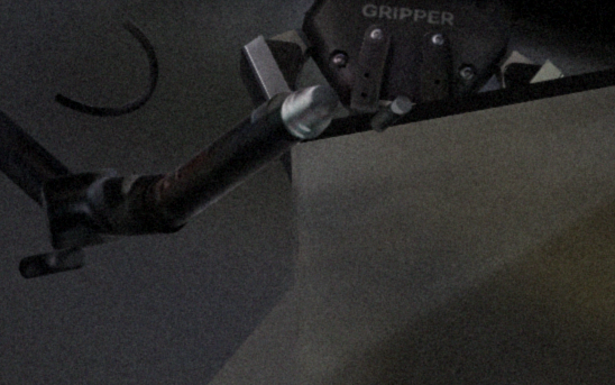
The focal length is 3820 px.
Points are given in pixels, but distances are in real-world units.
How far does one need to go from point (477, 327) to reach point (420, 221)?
0.07 m

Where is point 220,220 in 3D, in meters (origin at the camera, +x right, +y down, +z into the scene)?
(-0.062, 0.020, 2.745)

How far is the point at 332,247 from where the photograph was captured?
147.3cm

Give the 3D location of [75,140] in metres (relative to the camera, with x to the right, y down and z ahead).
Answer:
(-0.170, -0.038, 2.801)

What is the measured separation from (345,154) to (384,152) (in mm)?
15

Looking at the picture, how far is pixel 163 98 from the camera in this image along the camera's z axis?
2830 millimetres

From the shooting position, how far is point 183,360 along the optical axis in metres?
2.66

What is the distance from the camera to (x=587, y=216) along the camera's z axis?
1495 millimetres

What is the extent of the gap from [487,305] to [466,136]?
0.10 metres

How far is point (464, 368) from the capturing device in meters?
1.55

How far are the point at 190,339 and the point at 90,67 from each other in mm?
280

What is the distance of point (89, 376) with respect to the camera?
2.65 meters

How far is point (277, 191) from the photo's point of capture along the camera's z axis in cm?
276.4

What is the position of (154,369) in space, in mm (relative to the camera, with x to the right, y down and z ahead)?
(-106, 123, 2651)

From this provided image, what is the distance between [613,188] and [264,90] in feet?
0.51

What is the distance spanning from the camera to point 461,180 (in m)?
1.46

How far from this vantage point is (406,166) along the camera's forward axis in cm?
144.8
